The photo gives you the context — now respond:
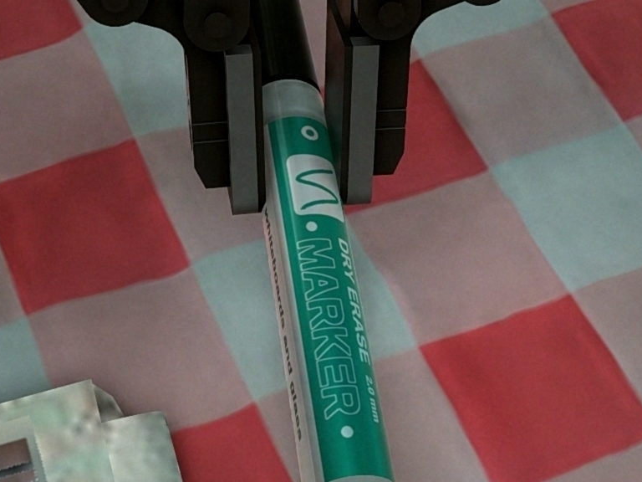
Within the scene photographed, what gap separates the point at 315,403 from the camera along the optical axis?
9.92 inches

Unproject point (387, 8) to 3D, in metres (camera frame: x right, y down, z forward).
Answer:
(0.012, -0.043, 0.260)

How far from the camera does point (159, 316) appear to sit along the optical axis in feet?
1.08

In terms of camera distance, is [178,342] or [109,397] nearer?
[109,397]

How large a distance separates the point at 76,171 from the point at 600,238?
0.428 ft

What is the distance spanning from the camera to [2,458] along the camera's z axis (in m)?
0.29

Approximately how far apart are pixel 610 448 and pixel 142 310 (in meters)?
0.11

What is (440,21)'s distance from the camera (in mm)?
387

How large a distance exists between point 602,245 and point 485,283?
0.104 feet

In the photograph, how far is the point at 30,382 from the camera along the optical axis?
315mm

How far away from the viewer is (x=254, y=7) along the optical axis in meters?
0.31

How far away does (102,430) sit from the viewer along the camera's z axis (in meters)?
0.30

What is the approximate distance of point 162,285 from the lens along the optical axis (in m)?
0.34

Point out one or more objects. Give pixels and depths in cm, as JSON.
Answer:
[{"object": "green marker", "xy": [346, 380], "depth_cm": 25.4}]

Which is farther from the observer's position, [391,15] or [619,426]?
[619,426]

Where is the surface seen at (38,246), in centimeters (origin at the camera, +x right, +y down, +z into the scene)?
(-6.7, 0.1, 33.5)

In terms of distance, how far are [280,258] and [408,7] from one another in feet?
0.17

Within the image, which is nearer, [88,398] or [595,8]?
[88,398]
